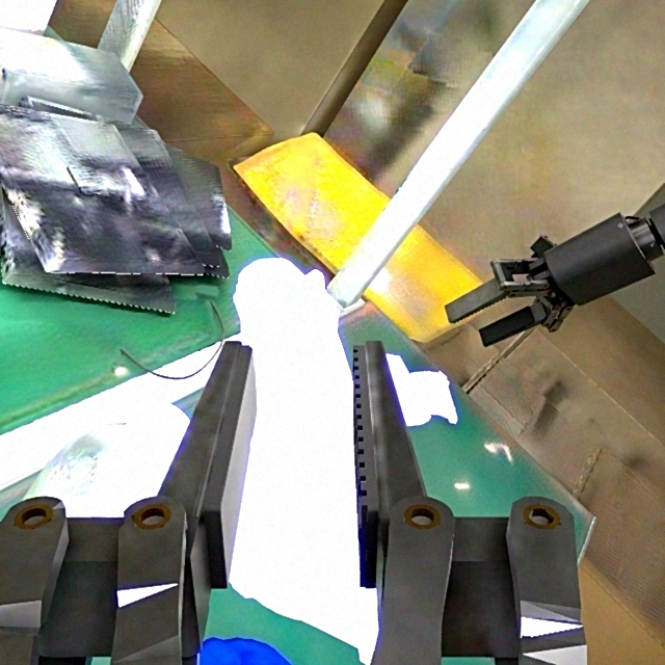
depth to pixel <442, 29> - 1.44 meters
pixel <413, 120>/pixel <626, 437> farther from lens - pixel <626, 437>
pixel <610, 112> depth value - 1.33 meters
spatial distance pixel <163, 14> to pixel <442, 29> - 0.83 meters
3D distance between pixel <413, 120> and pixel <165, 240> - 0.92 meters
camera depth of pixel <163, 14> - 1.90 meters
